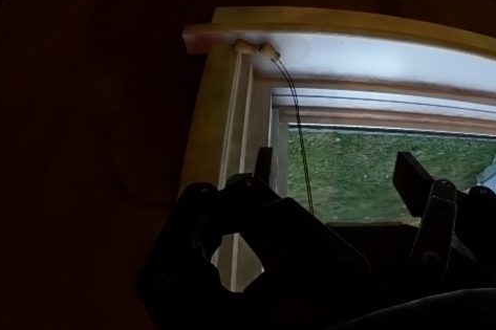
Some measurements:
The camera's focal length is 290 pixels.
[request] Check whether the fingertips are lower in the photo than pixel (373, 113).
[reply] yes
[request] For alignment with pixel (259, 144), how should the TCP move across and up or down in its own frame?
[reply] left by 6.1cm / down by 7.3cm
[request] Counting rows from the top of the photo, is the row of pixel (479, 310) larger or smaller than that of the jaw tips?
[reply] larger
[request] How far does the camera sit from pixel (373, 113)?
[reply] 45.1cm
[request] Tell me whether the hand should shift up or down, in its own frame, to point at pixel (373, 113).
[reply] down
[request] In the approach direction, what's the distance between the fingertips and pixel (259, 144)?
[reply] 19.3cm
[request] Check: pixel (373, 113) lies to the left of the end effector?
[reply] no
